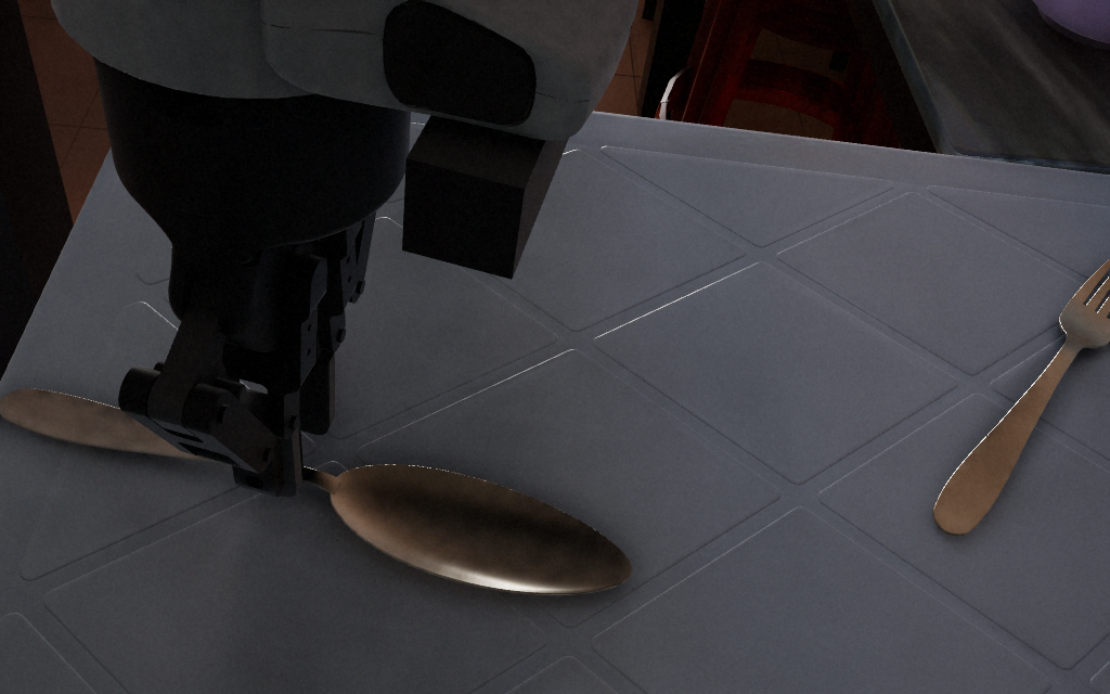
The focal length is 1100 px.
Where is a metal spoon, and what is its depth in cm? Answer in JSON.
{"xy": [564, 551], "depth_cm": 38.4}
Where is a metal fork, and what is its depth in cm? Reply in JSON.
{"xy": [971, 499], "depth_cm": 43.1}
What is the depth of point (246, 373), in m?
0.321
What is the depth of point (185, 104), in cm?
24.4
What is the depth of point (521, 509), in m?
0.393
